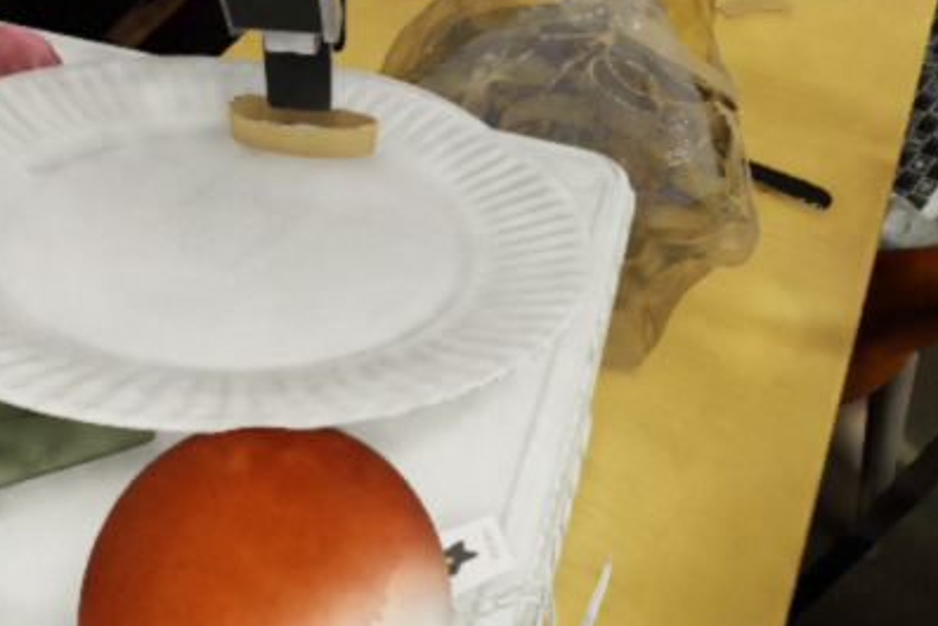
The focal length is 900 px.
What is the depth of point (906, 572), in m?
1.15
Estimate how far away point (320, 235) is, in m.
0.29
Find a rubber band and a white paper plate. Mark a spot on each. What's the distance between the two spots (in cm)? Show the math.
Rubber band: pixel (336, 124), depth ≈ 34.2 cm
White paper plate: pixel (334, 308), depth ≈ 25.7 cm
Offset across the image ≈ 7.0 cm
Depth offset = 34.2 - 25.7 = 8.5 cm
Straight-line distance = sqrt(offset across the image^2 + depth offset^2) = sqrt(7.0^2 + 8.5^2) = 11.0 cm
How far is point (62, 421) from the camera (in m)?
0.25
